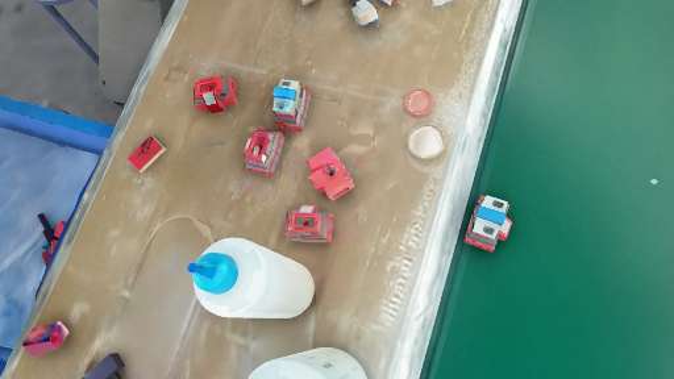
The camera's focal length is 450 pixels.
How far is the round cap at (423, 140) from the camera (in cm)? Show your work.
True size ≈ 4.0 cm
Opposite edges: (408, 140), (446, 140)
Apparent size = 446 - 408 = 38 px
Distance from the camera = focal length × true size / apparent size = 450 × 4.0 / 38 = 47.4 cm
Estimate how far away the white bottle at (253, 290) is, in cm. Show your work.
True size ≈ 5.7 cm
Opposite edges: (252, 317), (255, 243)
Apparent size = √((255 - 252)² + (317 - 243)²) = 74 px
Distance from the camera = focal length × true size / apparent size = 450 × 5.7 / 74 = 34.7 cm
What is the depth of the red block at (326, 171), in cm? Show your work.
True size ≈ 5.0 cm
Opposite edges: (315, 155), (341, 194)
Apparent size = √((341 - 315)² + (194 - 155)²) = 47 px
Distance from the camera = focal length × true size / apparent size = 450 × 5.0 / 47 = 47.9 cm
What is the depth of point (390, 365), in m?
0.436
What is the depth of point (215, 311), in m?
0.322
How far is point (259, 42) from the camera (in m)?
0.567
